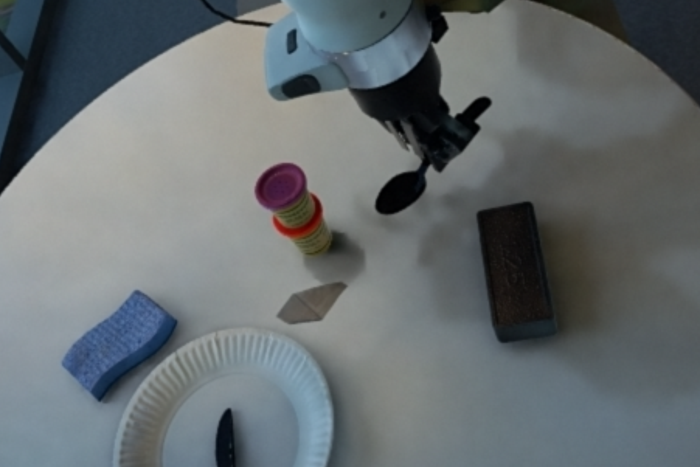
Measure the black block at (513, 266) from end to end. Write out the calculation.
Actual size: about 12.7 cm
Endpoints: (502, 206), (527, 339)
Size in pixels = sqrt((527 - 502)^2 + (339 - 206)^2) = 135 px
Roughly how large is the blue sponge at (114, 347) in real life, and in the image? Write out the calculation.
Actual size: about 11.4 cm
Endpoints: (77, 380), (161, 307)
Size in pixels = sqrt((161 - 77)^2 + (380 - 307)^2) = 111 px
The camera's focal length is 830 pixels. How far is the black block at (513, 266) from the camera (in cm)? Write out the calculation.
Depth = focal length * actual size / size in pixels = 830 * 12.7 / 135 = 78.1 cm
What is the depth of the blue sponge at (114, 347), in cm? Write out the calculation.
Depth = focal length * actual size / size in pixels = 830 * 11.4 / 111 = 85.2 cm
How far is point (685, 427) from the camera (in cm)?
63.9
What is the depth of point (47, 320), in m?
0.94
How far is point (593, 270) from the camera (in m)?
0.73
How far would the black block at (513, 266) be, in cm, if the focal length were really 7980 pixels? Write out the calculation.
Depth = focal length * actual size / size in pixels = 7980 * 12.7 / 135 = 750.7 cm
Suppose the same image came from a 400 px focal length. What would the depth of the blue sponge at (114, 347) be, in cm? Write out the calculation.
Depth = focal length * actual size / size in pixels = 400 * 11.4 / 111 = 41.1 cm
